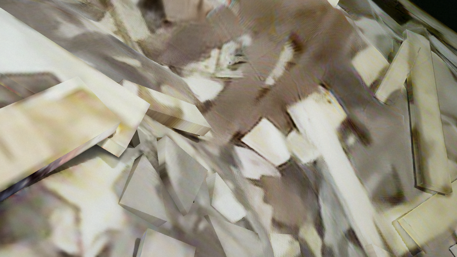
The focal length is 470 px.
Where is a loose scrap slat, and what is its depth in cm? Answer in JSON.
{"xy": [77, 126], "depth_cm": 34.2}
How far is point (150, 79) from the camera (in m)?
0.818
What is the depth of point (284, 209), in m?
0.833
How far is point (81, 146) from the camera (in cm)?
33.6
